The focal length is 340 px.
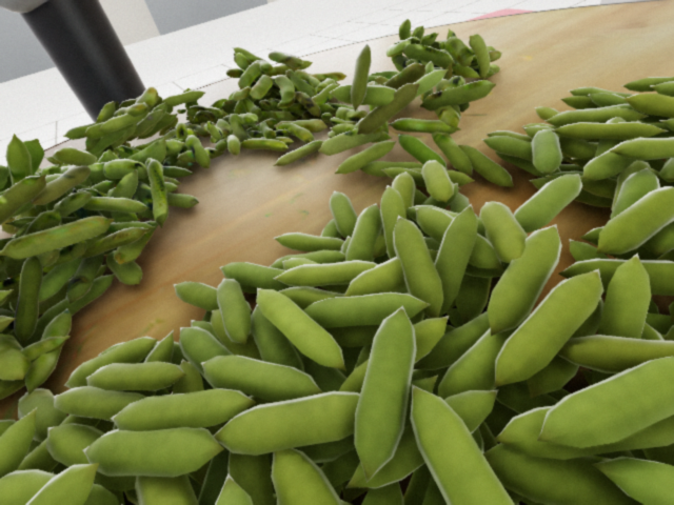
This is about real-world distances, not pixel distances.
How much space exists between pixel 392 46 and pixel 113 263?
0.310 metres

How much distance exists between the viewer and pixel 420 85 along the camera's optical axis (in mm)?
216

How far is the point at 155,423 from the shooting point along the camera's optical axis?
0.102 m

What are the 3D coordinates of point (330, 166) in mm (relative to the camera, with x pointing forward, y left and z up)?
(266, 5, 68)

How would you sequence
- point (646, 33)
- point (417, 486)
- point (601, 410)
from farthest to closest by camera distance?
point (646, 33) → point (417, 486) → point (601, 410)

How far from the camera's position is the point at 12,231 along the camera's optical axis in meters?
0.270

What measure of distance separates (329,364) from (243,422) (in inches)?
1.17

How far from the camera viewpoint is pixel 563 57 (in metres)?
0.345

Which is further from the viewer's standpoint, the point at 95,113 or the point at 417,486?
the point at 95,113

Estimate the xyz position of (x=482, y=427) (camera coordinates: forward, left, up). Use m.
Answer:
(0.106, -0.046, -0.055)

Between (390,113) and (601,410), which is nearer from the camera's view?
(601,410)

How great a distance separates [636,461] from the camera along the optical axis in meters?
0.075

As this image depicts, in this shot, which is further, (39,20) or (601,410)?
(39,20)

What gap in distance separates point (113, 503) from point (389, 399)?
3.50 inches

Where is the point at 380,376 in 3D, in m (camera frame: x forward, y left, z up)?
(0.094, -0.012, -0.034)

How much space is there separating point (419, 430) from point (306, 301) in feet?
0.209

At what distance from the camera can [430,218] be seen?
0.484ft

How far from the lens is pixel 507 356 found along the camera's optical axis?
99 millimetres

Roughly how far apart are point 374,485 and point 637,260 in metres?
0.105

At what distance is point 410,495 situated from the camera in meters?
0.101

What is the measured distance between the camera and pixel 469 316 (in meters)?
0.135

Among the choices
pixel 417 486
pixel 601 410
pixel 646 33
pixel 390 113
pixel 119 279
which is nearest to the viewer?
pixel 601 410

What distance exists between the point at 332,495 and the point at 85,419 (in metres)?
0.103
